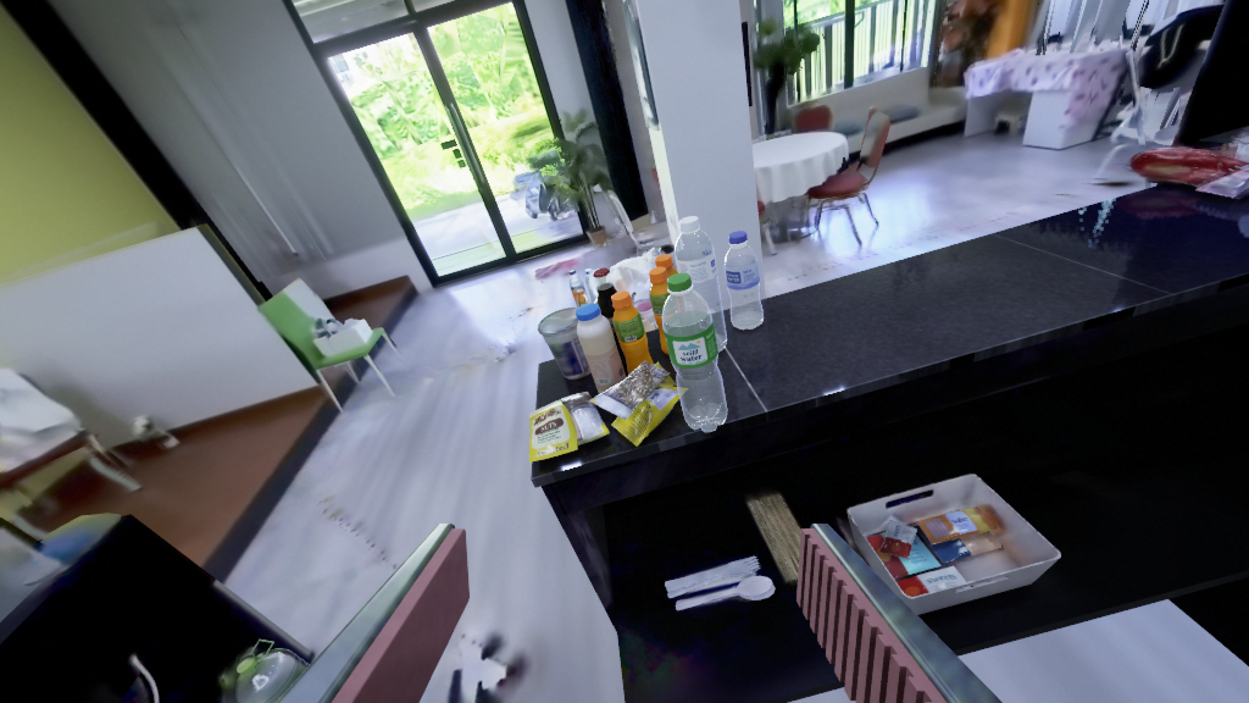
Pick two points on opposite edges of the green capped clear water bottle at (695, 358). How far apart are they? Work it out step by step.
Actual size ≈ 6.1 cm
Edges: (672, 364), (718, 353)
Size in pixels = √((718 − 672)² + (364 − 353)²) = 47 px
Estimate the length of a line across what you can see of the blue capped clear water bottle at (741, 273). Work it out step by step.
Actual size ≈ 15.9 cm
Edges: (739, 244), (747, 329)
Size in pixels = √((747 − 739)² + (329 − 244)²) = 85 px
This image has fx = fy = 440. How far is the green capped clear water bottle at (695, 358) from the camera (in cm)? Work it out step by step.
Depth = focal length × actual size / size in pixels = 440 × 6.1 / 47 = 57.1 cm
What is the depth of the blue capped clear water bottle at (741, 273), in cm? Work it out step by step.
Depth = focal length × actual size / size in pixels = 440 × 15.9 / 85 = 82.3 cm
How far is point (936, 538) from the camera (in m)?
0.796
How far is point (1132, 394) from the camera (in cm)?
97.5
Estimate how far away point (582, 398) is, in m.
0.714
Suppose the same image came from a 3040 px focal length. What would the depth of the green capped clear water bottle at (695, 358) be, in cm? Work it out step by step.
Depth = focal length × actual size / size in pixels = 3040 × 6.1 / 47 = 394.6 cm
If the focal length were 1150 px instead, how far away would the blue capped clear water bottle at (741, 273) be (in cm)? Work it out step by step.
Depth = focal length × actual size / size in pixels = 1150 × 15.9 / 85 = 215.1 cm
